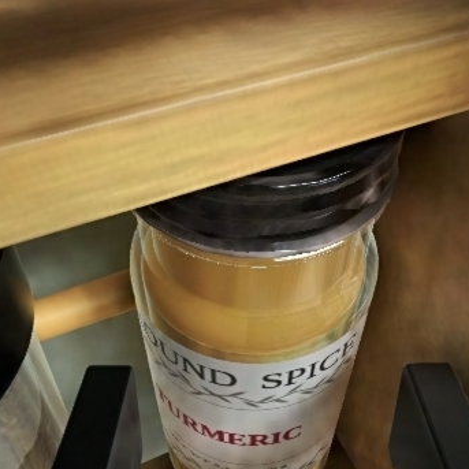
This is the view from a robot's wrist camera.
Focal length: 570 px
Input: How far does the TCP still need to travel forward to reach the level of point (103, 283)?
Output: About 39 mm
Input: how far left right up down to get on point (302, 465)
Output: Right: 10 mm and down: 36 mm
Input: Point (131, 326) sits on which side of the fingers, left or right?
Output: Left
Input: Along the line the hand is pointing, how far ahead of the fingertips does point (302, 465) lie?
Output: About 16 mm
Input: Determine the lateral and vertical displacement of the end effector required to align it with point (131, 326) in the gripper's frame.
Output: Left: 38 mm and down: 37 mm
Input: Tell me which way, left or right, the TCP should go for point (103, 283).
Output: Left
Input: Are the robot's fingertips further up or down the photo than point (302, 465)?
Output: Up
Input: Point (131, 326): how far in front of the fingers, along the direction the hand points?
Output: About 68 mm
